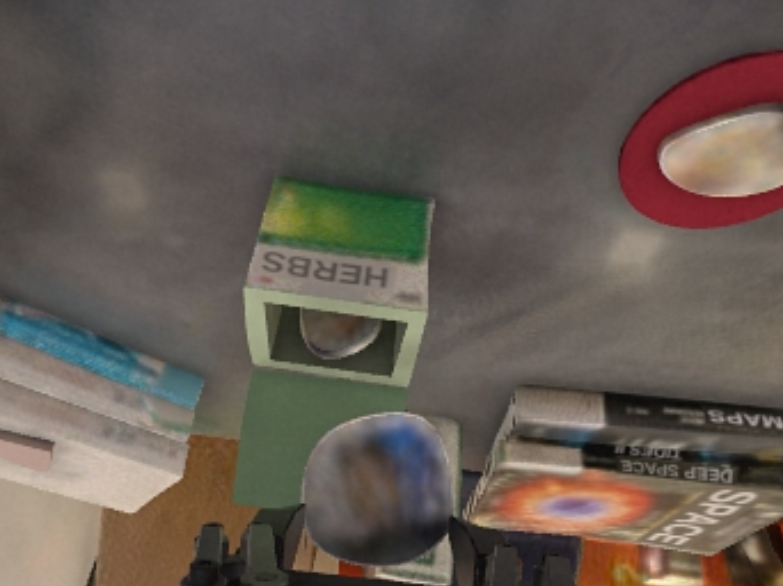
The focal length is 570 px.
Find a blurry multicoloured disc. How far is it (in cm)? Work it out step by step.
Pixel: (388, 497)
Endpoints: (378, 414), (378, 567)
Size in pixels = 567 - 414 = 153 px
True size ≈ 6.2 cm
Distance from the camera = focal length · true size / size in pixels = 570 · 6.2 / 153 = 23.1 cm
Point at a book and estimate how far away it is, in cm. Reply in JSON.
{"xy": [523, 486], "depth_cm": 46.9}
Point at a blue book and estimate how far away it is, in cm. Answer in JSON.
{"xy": [127, 367], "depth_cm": 44.0}
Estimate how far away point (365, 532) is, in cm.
23.1
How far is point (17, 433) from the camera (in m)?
0.407
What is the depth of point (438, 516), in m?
0.232
